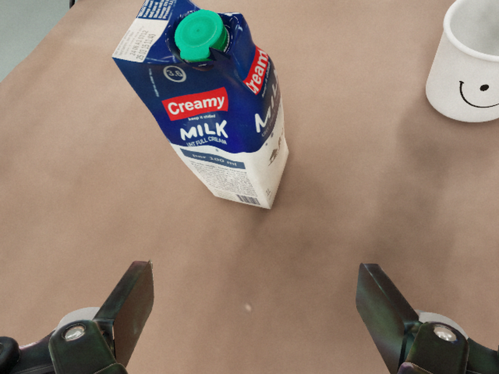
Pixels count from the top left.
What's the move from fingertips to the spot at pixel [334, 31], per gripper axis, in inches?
right by 4.6 inches, then up by 6.6 inches, then forward by 13.6 inches
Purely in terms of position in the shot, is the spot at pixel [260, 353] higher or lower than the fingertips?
lower
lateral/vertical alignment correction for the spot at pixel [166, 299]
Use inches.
left by 3.6 inches, then down by 5.1 inches
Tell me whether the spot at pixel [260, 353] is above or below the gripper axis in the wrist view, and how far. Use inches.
down by 5.8 inches
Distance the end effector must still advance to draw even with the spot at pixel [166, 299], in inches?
~5.9 inches
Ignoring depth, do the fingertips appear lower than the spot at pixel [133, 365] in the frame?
no
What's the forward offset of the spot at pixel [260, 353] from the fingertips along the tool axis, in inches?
~3.9 inches
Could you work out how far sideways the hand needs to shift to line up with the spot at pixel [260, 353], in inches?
right by 0.2 inches
